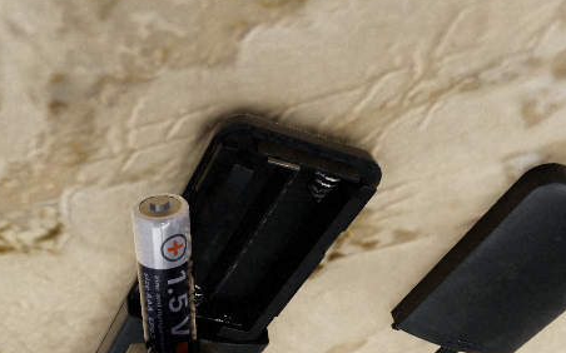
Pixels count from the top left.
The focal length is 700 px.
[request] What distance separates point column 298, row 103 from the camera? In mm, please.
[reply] Somewhere near 146 mm.
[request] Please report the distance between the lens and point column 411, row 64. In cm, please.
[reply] Maybe 14.5 cm.
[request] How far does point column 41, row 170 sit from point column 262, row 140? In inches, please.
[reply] ~1.9 in
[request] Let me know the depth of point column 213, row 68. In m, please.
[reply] Somewhere near 0.137 m.
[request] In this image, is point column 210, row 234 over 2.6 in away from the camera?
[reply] yes
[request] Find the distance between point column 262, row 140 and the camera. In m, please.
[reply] The depth is 0.141 m.
